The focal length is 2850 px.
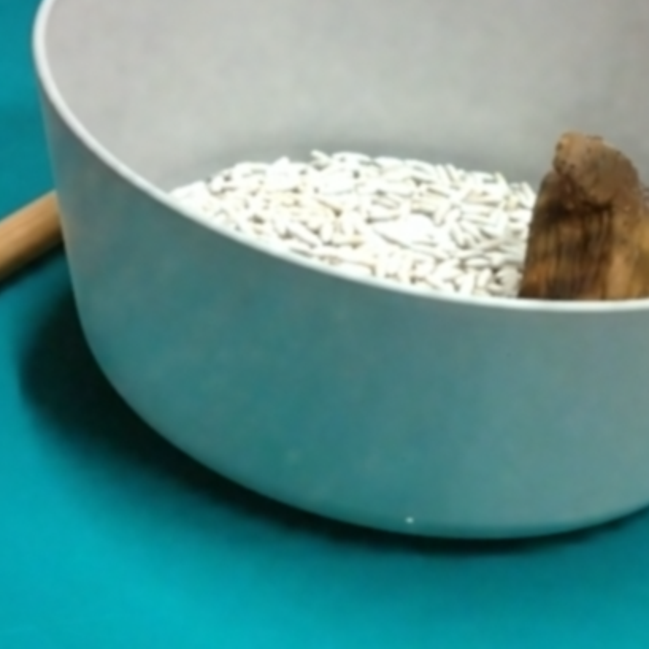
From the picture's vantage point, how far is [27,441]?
0.393 meters

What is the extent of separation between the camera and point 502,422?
362 mm

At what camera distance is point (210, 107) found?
443 millimetres

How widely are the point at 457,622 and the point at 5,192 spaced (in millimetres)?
119

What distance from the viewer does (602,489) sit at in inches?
14.91

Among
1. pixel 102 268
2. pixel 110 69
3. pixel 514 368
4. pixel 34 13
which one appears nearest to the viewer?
pixel 514 368

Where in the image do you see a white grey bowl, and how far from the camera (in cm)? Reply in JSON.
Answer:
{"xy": [181, 308], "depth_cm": 36.7}

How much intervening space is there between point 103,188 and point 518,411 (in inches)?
2.38

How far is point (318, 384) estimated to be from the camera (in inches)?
14.25

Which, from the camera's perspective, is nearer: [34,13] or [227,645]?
[227,645]

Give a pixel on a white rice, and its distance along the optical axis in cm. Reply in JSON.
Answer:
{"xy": [257, 181], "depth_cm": 44.2}

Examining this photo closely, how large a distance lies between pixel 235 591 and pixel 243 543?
0.035ft

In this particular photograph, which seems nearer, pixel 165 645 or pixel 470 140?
pixel 165 645

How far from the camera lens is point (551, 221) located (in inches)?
16.04

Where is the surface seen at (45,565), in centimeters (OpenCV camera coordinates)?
(-3.6, 3.1, 37.0)

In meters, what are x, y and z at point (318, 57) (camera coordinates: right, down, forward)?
(-0.001, -0.042, 0.451)

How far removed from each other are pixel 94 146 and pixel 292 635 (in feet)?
0.222

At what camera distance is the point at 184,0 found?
1.424ft

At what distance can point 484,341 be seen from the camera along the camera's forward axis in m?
0.351
